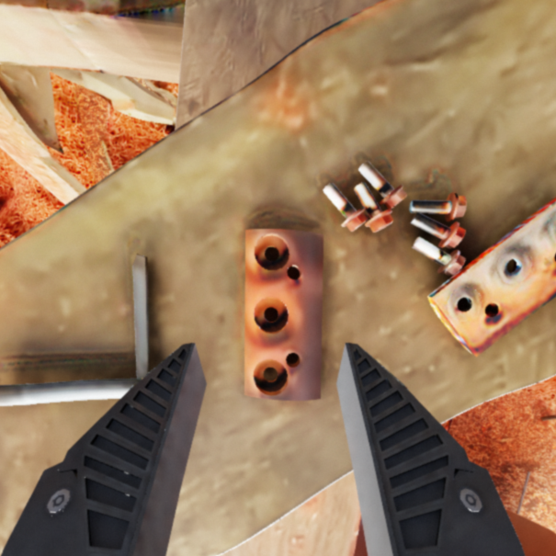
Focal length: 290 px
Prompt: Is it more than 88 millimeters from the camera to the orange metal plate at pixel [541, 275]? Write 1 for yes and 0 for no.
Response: 1

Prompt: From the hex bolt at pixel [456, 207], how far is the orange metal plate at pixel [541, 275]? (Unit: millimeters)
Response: 47 millimeters

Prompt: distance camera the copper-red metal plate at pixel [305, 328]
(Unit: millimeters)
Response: 126 millimeters

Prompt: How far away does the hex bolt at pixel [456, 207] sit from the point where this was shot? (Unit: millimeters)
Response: 118 millimeters

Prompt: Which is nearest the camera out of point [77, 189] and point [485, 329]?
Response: point [485, 329]

